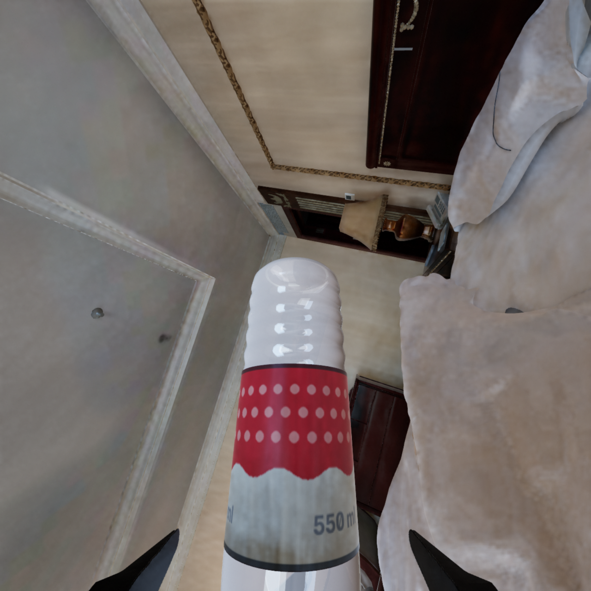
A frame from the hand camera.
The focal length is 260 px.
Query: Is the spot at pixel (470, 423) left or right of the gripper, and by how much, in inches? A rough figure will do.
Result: 10 in right.
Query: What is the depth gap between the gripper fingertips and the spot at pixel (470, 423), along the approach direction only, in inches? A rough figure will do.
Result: 11 in.
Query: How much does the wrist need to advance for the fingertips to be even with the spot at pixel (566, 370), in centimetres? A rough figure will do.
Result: 16 cm.
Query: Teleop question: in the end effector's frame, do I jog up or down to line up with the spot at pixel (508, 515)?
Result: Down.
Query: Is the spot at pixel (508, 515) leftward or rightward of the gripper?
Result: Right.
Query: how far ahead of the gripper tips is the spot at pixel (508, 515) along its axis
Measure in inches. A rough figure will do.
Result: 7 in.
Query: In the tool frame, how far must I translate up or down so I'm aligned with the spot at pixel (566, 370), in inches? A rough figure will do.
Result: 2 in up.
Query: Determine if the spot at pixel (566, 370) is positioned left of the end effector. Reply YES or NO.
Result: NO.
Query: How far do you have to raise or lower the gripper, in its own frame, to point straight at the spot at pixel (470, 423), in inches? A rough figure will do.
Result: 2 in down.
